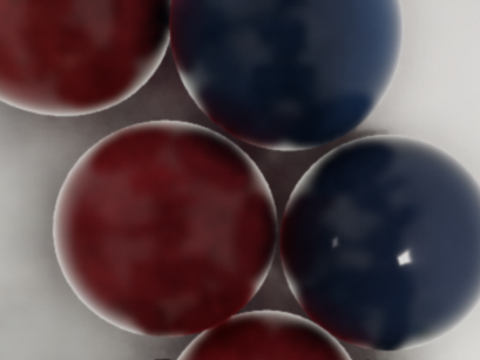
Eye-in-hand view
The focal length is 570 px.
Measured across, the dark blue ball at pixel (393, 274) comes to 0.03 meters.
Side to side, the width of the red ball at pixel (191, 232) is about 0.03 meters.
